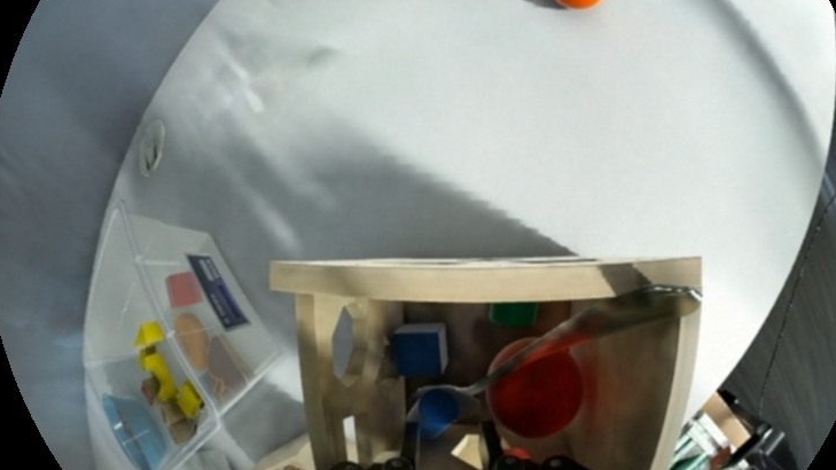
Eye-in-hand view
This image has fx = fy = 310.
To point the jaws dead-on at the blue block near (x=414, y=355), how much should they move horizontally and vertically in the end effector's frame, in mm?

left 21, up 36

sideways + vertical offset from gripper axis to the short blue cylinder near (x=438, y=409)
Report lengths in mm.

left 6, up 2

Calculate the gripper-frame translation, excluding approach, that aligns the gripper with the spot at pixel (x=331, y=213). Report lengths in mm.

left 92, up 132

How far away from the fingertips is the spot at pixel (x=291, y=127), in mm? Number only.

268

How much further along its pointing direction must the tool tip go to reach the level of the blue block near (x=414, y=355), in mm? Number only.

37

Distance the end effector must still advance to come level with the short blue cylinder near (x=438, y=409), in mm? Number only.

26

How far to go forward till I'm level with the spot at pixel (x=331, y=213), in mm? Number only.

87

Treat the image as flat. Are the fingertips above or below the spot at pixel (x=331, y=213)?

below

